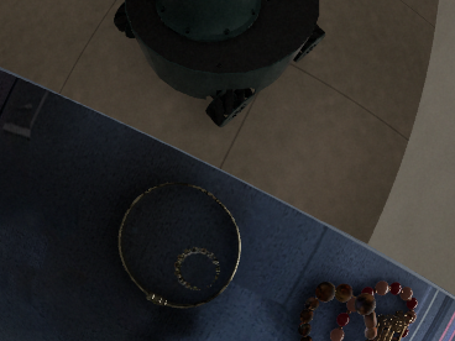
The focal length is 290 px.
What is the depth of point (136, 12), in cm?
58.6
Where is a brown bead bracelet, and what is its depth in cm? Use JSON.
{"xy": [364, 307], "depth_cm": 12.6}
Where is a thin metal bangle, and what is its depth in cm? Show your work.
Location: (158, 300)
Edges: (134, 200), (223, 289)
Apparent span = √((223 - 134)² + (289 - 200)²) = 126 px
Actual span ≈ 6.0 cm
Depth = focal length · actual span / apparent span = 290 · 6.0 / 126 = 13.8 cm
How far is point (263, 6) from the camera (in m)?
0.583
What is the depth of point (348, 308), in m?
0.139
